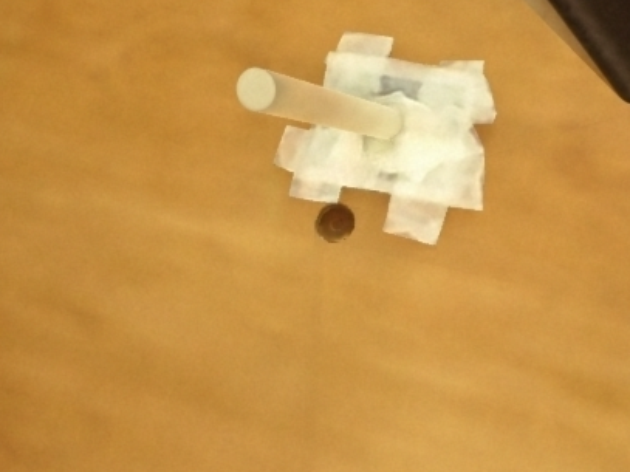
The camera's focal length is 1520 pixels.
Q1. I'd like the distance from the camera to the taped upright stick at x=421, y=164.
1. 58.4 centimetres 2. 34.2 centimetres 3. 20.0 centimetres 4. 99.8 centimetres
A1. 2.

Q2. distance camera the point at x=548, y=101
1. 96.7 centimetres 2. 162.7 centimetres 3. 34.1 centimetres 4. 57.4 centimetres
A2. 3.

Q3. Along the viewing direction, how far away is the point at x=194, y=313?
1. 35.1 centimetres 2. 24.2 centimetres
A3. 1.

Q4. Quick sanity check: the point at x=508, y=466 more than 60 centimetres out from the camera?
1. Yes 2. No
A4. 2.

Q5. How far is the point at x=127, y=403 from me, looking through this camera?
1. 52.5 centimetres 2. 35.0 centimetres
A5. 2.

